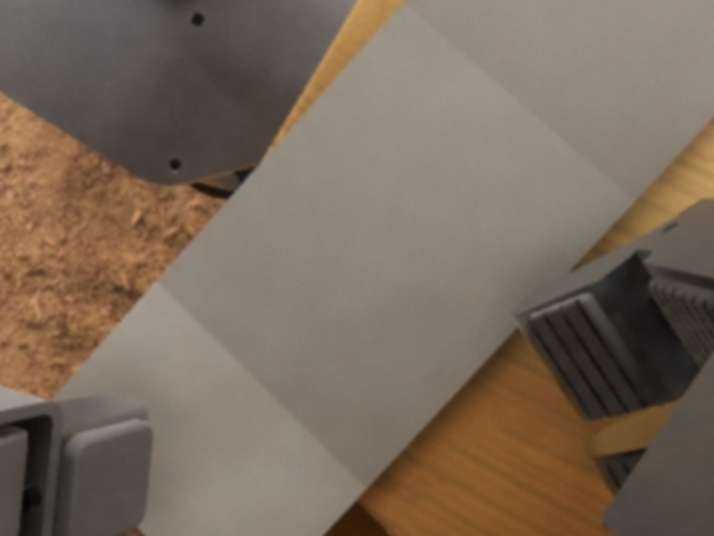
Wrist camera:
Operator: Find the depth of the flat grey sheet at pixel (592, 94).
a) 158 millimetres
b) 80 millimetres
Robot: a)
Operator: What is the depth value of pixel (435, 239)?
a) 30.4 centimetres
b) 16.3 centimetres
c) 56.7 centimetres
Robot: b)
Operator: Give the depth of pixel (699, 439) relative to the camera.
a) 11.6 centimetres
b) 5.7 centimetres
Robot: b)
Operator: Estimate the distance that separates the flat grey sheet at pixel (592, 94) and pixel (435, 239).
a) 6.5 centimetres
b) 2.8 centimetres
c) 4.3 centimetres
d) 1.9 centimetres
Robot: c)
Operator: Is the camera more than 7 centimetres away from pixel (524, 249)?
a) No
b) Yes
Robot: b)
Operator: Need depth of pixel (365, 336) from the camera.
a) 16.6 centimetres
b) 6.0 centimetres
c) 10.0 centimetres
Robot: a)
